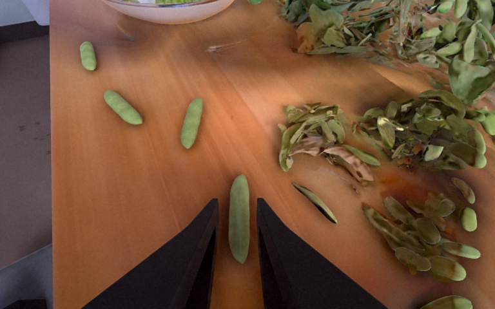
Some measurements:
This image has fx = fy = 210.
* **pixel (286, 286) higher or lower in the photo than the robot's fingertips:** lower
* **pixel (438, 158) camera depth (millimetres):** 162
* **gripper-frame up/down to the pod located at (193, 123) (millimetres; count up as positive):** 22
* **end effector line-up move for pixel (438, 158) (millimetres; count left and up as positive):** -155, 0
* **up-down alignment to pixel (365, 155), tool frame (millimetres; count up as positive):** 9
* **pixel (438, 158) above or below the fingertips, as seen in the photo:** above
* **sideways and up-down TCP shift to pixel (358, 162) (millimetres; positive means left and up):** -71, 17
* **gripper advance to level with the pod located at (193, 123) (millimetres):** 71
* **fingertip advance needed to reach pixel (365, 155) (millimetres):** 40
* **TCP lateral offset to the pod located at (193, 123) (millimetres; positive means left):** 36
